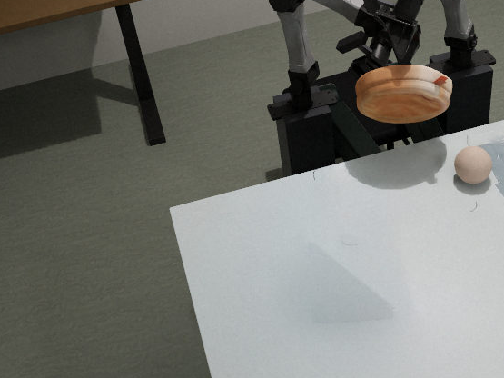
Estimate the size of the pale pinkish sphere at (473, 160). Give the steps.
Real size ≈ 8.7 cm
Edges: (473, 146), (473, 183)
Size in the image = 183 − 146 = 37 px
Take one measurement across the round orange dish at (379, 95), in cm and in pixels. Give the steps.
Real size ≈ 22.3 cm
Edges: (355, 94), (451, 94)
Size in the image = 451 − 355 = 96 px
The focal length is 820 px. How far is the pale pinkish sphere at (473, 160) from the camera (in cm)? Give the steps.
Depth = focal length × real size / size in the image = 820 × 8.7 / 37 = 192.8 cm
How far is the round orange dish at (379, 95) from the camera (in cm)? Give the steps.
Depth = focal length × real size / size in the image = 820 × 22.3 / 96 = 190.5 cm
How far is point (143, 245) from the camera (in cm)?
303.2
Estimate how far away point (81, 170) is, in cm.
340.7
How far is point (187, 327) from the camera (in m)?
2.72
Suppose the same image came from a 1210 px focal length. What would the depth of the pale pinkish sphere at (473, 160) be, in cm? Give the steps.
Depth = focal length × real size / size in the image = 1210 × 8.7 / 37 = 284.5 cm
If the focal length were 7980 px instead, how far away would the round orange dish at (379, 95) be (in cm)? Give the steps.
Depth = focal length × real size / size in the image = 7980 × 22.3 / 96 = 1853.7 cm
